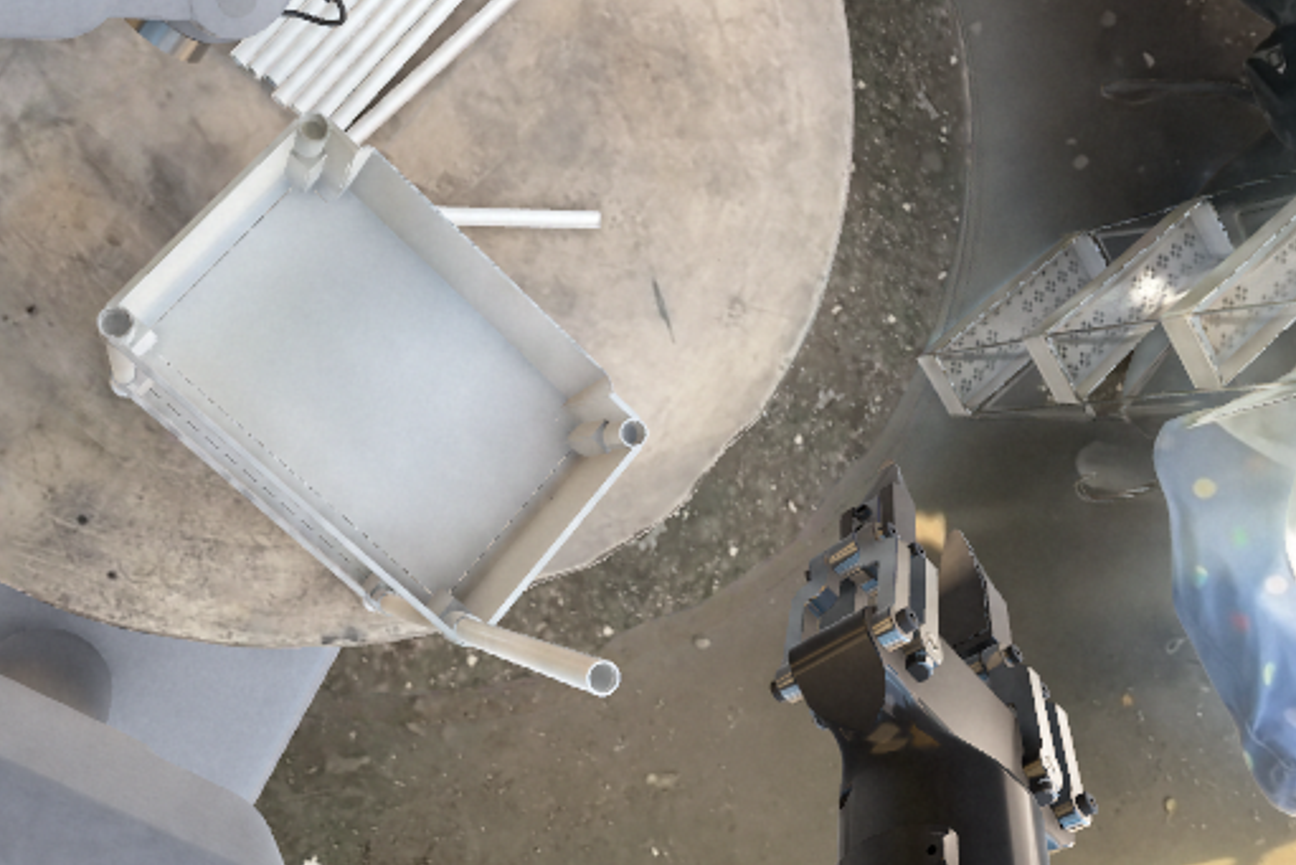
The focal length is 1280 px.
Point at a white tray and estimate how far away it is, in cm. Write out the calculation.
Position in the image: (417, 440)
Edges: (200, 210), (570, 533)
Span in the image = √((570 - 200)² + (533 - 210)²) = 491 px
Real span ≈ 27.7 cm
Depth = focal length · real span / span in the image = 1280 · 27.7 / 491 = 72.2 cm
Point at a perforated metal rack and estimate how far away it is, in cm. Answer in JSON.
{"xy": [1094, 318], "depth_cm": 179.3}
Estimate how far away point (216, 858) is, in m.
0.470
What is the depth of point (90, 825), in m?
0.445
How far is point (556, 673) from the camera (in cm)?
55.1
